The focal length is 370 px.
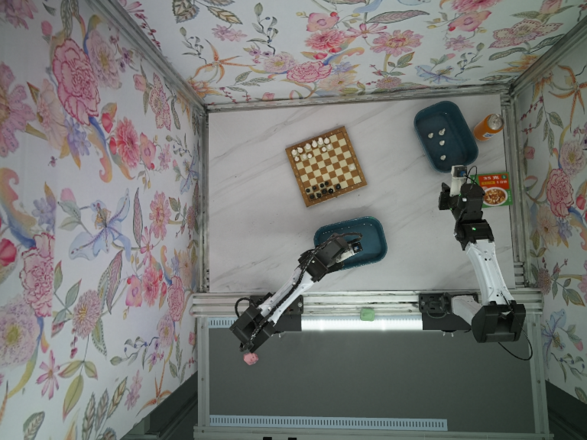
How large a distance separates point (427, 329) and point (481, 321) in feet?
1.404

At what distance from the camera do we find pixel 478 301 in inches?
50.45

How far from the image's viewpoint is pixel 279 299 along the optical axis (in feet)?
3.177

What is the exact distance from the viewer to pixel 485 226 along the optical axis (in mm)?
991

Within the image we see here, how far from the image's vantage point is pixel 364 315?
130.8 cm

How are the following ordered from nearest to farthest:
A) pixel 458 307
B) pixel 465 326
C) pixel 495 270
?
pixel 495 270
pixel 458 307
pixel 465 326

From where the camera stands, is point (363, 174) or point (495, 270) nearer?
point (495, 270)

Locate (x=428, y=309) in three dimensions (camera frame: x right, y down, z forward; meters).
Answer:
(0.473, 0.315, 1.296)

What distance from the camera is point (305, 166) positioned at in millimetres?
1382

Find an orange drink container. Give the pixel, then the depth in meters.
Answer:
[494, 123], 1.227 meters

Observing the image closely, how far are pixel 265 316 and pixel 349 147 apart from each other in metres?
0.734

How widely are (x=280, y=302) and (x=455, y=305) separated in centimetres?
56.0

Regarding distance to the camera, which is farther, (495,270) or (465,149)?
(465,149)

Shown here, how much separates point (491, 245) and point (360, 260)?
47.8 centimetres

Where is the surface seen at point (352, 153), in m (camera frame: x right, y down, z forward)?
(0.219, -0.248, 1.367)

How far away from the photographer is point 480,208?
3.272 feet

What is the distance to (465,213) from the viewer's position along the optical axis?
1010mm

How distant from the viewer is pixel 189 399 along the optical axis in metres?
1.761
